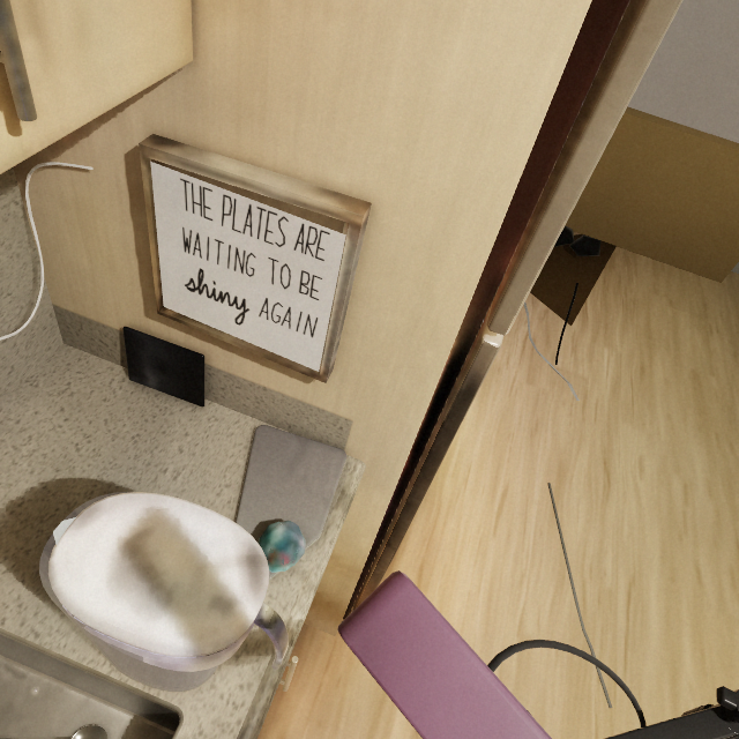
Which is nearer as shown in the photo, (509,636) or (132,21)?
(132,21)

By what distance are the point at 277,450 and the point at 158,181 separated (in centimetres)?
47.5

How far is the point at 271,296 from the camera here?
77.7cm

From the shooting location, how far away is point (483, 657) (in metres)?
1.686

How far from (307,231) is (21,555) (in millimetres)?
606

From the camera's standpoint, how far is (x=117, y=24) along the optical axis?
48.7 centimetres

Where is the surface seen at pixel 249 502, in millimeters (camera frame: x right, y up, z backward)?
(-189, -211, -913)

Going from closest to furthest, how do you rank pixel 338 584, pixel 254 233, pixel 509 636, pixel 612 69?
pixel 612 69 → pixel 254 233 → pixel 338 584 → pixel 509 636

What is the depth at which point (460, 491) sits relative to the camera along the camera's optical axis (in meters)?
2.054

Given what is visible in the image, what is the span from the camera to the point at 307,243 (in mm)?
698

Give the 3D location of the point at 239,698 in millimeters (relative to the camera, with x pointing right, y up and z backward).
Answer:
(-168, -424, -744)

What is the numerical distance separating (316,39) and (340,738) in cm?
157.0

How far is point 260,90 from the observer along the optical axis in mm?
619

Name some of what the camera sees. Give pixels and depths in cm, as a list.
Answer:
- framed sign [282,311]: 79.0 cm
- black rectangular panel [177,367]: 98.2 cm
- water filter pitcher [195,662]: 55.8 cm
- teal scrubber [284,543]: 83.3 cm
- white lid [119,542]: 58.4 cm

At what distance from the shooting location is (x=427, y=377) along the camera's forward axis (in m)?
0.830

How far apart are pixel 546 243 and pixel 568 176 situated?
0.278ft

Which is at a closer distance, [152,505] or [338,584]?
[152,505]

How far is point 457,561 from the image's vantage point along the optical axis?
1872mm
